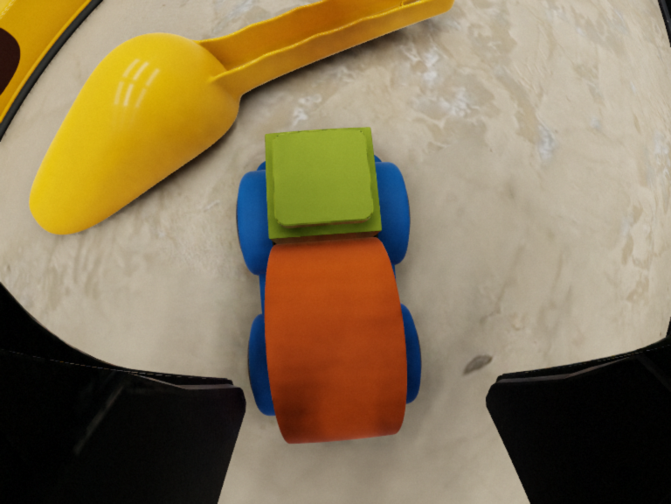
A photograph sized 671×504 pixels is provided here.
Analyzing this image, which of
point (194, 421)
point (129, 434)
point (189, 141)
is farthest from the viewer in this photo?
point (189, 141)

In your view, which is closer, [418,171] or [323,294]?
[323,294]

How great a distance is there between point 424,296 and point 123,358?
0.437 ft

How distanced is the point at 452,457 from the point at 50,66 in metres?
0.311

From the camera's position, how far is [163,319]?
0.126 metres

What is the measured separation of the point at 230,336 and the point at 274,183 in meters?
0.069

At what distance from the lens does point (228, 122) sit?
124 mm

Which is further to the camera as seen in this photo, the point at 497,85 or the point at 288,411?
the point at 497,85

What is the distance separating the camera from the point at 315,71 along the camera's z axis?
0.447ft

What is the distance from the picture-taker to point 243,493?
12.1 centimetres

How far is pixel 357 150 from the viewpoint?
3.55 inches

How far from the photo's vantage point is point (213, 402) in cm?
7.4

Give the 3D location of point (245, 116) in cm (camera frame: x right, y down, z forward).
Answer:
(-3.9, -5.8, 13.3)

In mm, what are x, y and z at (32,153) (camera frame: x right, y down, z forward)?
(-170, -55, 128)

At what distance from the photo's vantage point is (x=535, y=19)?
146mm

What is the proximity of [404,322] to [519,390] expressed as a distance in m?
0.042

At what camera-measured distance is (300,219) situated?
0.088 meters
